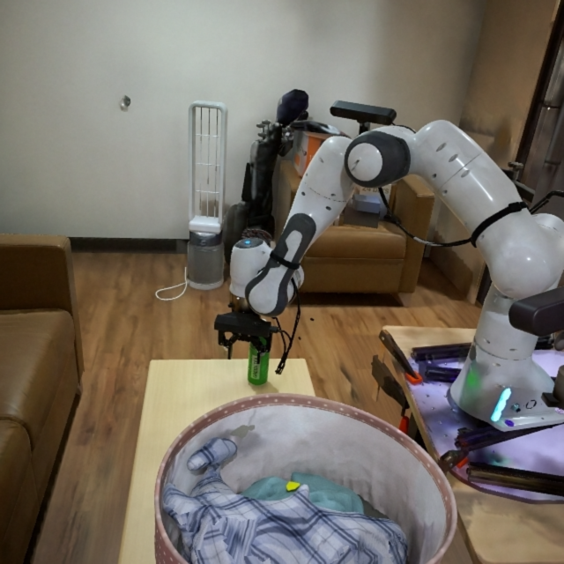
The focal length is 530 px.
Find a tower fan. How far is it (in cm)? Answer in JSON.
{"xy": [204, 231], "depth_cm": 291.2}
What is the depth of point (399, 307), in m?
3.04
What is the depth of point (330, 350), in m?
2.59
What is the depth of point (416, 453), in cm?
75.1
